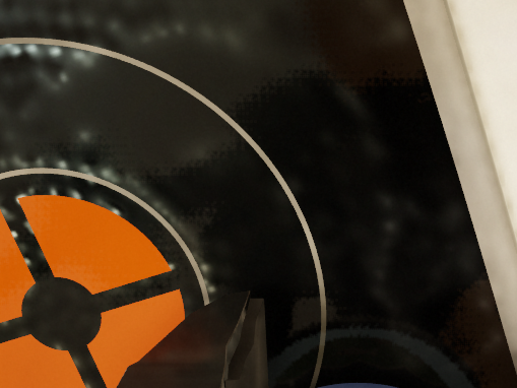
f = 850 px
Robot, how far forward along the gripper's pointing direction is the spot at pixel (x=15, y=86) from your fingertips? Looks like 8 millimeters.
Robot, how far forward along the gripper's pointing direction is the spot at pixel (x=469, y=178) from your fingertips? Looks like 8 millimeters.
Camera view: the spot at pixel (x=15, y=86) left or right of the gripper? The spot at pixel (x=15, y=86)? left.
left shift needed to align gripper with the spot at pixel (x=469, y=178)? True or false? False.
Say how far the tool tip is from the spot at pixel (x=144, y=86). Around 70 millimeters, I'd say.
